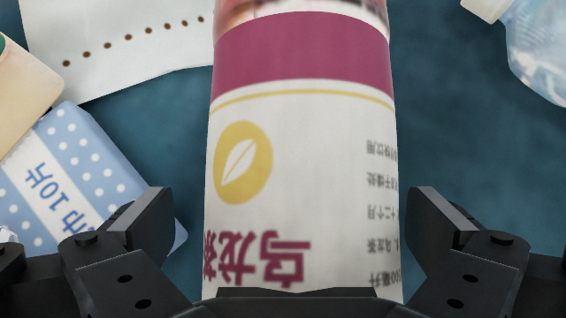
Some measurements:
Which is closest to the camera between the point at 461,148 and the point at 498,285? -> the point at 498,285
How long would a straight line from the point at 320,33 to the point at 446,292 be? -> 0.075 m
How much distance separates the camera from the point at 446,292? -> 0.064 m
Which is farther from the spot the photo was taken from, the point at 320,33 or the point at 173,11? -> the point at 173,11
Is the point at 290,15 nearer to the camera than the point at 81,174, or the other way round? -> the point at 290,15
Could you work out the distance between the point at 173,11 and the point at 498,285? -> 0.164 m
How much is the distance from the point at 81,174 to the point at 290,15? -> 0.099 m
